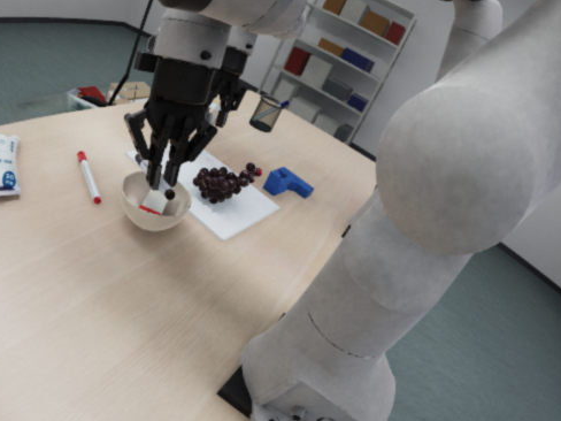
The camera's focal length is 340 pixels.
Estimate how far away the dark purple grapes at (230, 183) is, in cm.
64.4
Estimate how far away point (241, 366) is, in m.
0.37
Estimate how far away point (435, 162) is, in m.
0.15
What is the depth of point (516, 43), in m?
0.16
